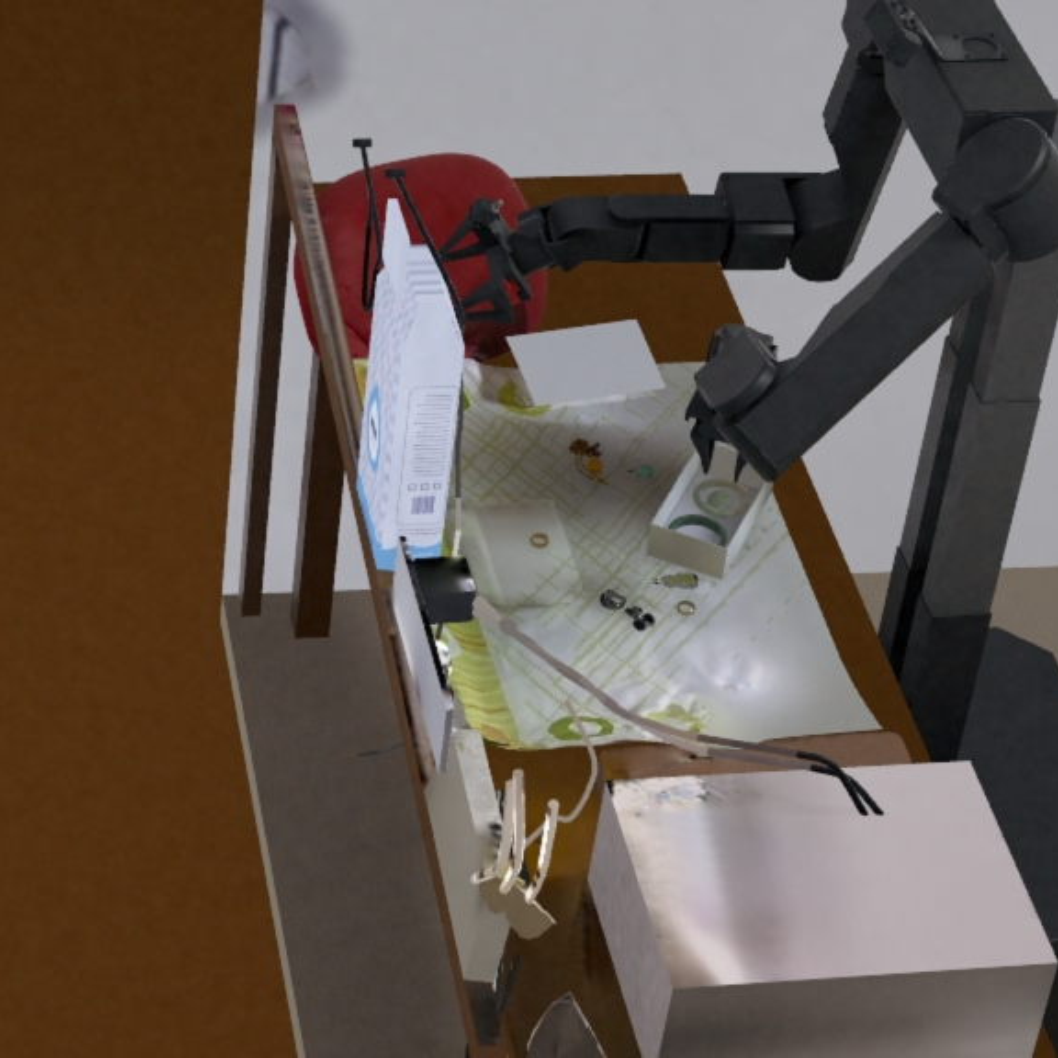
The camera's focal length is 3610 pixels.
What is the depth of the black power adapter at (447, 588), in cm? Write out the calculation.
Real size ≈ 7.2 cm
Endpoints: (439, 556), (456, 622)
Size in pixels = √((456 - 439)² + (622 - 556)²) = 68 px
Distance from the camera = focal length × real size / size in pixels = 3610 × 7.2 / 68 = 382.2 cm
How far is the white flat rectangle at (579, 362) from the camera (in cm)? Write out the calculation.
Real size ≈ 17.1 cm
Endpoints: (521, 371), (651, 353)
Size in pixels = √((651 - 521)² + (371 - 353)²) = 131 px
Distance from the camera = focal length × real size / size in pixels = 3610 × 17.1 / 131 = 471.2 cm
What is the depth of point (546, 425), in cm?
445.4
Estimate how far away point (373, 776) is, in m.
5.043
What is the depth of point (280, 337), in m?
4.979
